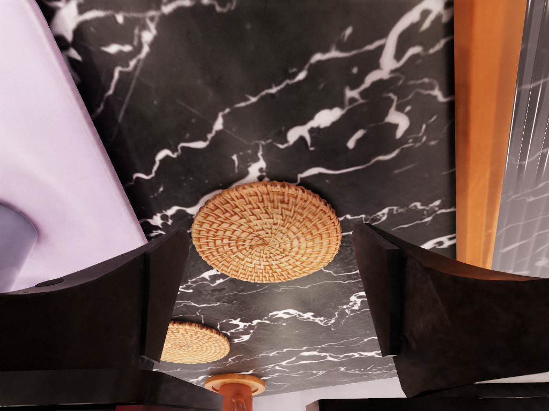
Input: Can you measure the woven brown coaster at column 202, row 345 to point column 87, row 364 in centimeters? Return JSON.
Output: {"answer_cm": 25.1}
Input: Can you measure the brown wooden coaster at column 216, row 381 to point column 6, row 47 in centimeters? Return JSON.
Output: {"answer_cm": 41.8}
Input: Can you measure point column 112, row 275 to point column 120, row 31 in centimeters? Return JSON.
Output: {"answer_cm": 9.5}
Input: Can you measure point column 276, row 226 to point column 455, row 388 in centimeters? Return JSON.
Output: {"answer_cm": 11.5}
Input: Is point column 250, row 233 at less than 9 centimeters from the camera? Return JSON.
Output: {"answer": false}
